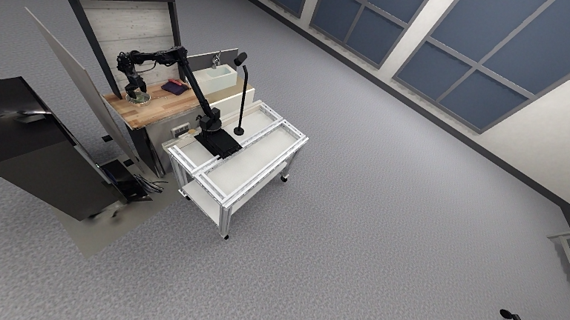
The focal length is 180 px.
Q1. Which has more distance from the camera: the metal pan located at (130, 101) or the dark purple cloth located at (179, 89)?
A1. the dark purple cloth

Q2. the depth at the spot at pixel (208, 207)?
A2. 1014 millimeters

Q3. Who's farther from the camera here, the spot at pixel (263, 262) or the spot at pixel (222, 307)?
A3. the spot at pixel (263, 262)

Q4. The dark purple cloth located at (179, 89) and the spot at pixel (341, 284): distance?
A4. 1529 millimeters

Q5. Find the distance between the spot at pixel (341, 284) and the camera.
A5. 1160 millimeters

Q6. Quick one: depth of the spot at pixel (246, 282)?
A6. 1018 millimeters

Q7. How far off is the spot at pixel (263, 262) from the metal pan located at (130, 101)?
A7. 1114 millimeters

